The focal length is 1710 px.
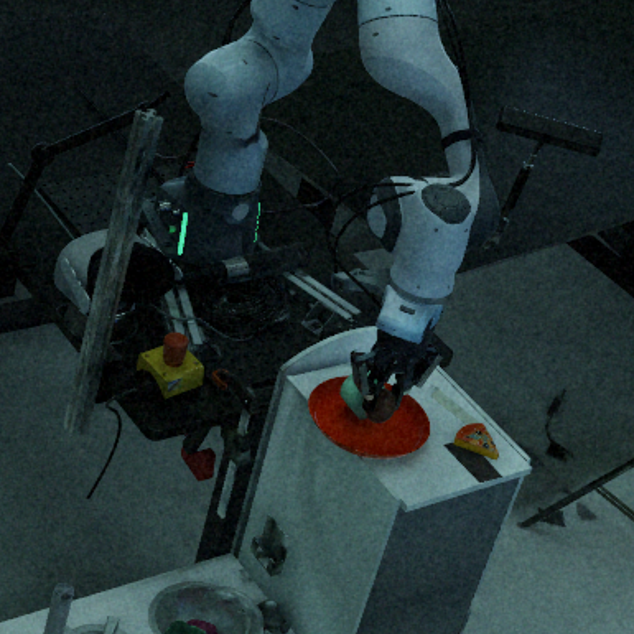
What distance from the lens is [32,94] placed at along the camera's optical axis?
3258 millimetres

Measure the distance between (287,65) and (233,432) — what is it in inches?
22.74

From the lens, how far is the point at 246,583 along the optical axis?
2.71 m

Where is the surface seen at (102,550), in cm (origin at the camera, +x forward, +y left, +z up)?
(333.2, 41.6, -45.4)

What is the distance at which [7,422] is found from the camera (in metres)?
3.57

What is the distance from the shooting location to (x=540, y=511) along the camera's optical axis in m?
3.67

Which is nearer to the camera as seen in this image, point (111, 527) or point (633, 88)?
point (111, 527)

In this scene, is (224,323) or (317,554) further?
(224,323)

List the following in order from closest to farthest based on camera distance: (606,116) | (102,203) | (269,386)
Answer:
(269,386)
(102,203)
(606,116)

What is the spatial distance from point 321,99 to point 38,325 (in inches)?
33.09

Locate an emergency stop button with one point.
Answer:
[172, 374]

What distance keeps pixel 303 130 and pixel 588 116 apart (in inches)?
28.47

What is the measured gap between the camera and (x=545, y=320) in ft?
14.29

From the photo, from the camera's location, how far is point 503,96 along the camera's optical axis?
3736 millimetres

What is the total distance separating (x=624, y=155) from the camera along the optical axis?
3.64 m

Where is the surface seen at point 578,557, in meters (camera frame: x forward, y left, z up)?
(3.636, -0.559, -0.514)

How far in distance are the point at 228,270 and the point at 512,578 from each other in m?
1.11

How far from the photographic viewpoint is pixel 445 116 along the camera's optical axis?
236.1 cm
